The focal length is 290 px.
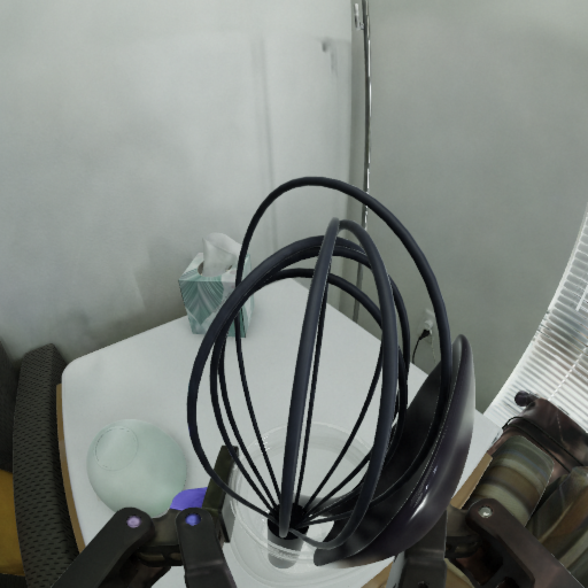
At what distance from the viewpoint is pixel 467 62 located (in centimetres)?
46.4

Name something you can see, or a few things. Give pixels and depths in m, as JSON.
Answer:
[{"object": "black whisk", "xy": [396, 366], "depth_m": 0.031}, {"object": "green bowl", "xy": [144, 471], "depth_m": 0.262}]

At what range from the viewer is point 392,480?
78 millimetres

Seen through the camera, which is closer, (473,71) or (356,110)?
(473,71)

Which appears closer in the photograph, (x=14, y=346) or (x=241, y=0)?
(x=241, y=0)

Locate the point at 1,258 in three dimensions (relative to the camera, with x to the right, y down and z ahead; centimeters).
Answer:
(-71.0, -8.5, 44.1)

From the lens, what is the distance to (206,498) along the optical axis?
0.249 ft

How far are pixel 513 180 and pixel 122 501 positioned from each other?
939 millimetres

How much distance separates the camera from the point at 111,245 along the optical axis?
2.047ft

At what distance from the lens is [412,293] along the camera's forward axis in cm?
91.6

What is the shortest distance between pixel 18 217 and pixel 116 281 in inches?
12.67

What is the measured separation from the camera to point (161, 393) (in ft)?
1.436

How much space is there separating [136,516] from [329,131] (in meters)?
0.993

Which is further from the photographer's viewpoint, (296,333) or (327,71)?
(327,71)

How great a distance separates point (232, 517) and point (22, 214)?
0.755 metres

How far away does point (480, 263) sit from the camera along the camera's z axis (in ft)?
2.207

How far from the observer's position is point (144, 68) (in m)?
0.460

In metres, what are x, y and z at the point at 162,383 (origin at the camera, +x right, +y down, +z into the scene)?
(-0.232, 0.157, 0.457)
